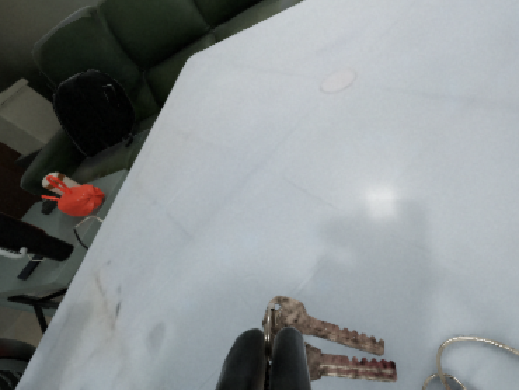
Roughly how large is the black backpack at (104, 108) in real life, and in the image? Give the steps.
Actual span ≈ 43.7 cm
Endpoints: (63, 130), (128, 97)
Span in the image = √((128 - 63)² + (130 - 97)²) = 73 px
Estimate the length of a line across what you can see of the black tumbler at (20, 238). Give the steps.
Actual span ≈ 11.8 cm
Endpoints: (13, 257), (27, 223)
Span in the image = √((27 - 13)² + (257 - 223)²) = 37 px
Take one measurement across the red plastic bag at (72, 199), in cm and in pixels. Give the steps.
Actual span ≈ 11.7 cm
Endpoints: (69, 214), (75, 186)
Span in the image = √((75 - 69)² + (214 - 186)²) = 29 px
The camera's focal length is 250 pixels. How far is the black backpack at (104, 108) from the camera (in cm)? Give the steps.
Distance = focal length × actual span / span in the image = 250 × 43.7 / 73 = 149.7 cm
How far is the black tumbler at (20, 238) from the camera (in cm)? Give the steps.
Distance = focal length × actual span / span in the image = 250 × 11.8 / 37 = 79.7 cm
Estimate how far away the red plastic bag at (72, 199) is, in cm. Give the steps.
Distance = focal length × actual span / span in the image = 250 × 11.7 / 29 = 100.9 cm
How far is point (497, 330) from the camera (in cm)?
14.3
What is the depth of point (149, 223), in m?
0.342
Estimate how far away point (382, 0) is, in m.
0.433
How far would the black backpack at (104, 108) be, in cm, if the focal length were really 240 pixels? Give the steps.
Distance = focal length × actual span / span in the image = 240 × 43.7 / 73 = 143.7 cm
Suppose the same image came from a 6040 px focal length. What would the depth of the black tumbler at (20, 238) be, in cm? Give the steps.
Distance = focal length × actual span / span in the image = 6040 × 11.8 / 37 = 1926.3 cm
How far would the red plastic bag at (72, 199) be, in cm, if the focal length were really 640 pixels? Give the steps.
Distance = focal length × actual span / span in the image = 640 × 11.7 / 29 = 258.2 cm
